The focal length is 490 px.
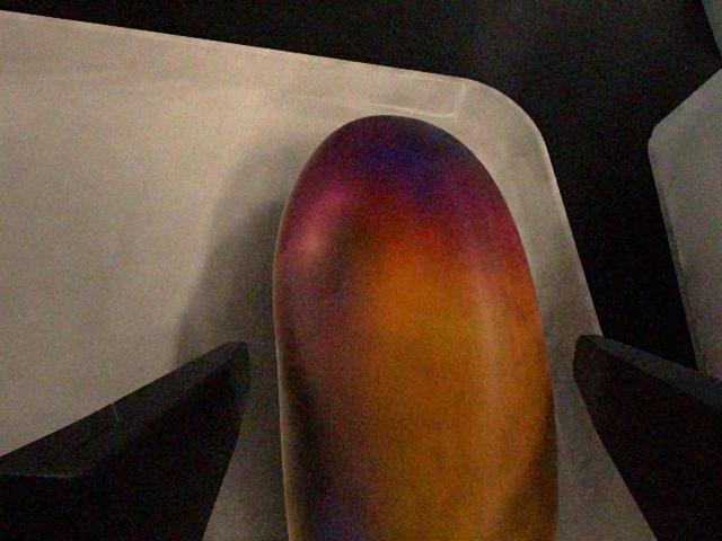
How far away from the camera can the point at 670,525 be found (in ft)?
0.259

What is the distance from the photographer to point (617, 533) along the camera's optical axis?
13.9 centimetres

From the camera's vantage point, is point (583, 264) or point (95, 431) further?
point (583, 264)

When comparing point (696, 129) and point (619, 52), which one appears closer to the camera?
point (696, 129)

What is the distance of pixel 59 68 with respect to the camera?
0.531 ft

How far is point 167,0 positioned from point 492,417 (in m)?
0.197

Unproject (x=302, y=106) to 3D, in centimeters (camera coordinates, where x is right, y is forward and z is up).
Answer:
(-2.2, 18.2, 6.1)

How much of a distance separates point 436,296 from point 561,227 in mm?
100

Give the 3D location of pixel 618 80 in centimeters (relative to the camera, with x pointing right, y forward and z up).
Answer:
(12.8, 24.1, 9.4)

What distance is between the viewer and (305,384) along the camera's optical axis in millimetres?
95

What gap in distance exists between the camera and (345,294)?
9.7 centimetres

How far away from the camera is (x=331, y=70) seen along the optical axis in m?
0.181

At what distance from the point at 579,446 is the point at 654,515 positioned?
7.1 cm

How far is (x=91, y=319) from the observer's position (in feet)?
0.438

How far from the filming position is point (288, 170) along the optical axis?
0.554 ft

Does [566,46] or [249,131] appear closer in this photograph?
[249,131]

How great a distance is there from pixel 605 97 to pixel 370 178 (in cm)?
18.1
